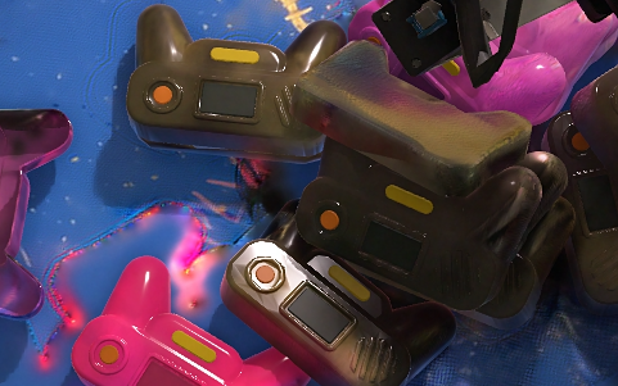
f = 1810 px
**Determine the distance from the dark brown controller located at (231, 151) to the point at (610, 28).
A. 22 centimetres
B. 43 centimetres**
A

**What is the Euclidean distance between the point at (44, 296) and the point at (508, 303)?
A. 24 centimetres
B. 12 centimetres**
A

**Can you measure the point at (267, 235) to the point at (488, 208)?
A. 13 centimetres
B. 27 centimetres**
A

